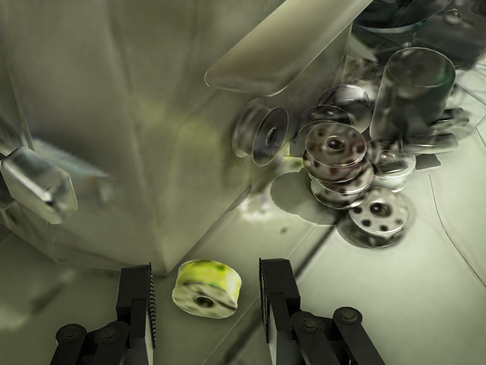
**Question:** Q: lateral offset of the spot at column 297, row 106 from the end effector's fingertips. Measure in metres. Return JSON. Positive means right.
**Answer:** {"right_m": 0.039}

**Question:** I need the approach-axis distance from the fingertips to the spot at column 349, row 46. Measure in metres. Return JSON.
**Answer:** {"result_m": 0.133}

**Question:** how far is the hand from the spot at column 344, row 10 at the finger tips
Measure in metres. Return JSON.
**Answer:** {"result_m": 0.083}

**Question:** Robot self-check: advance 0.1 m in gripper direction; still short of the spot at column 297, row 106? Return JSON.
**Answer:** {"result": false}

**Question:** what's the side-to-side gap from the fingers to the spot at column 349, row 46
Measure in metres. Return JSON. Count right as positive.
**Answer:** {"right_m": 0.073}

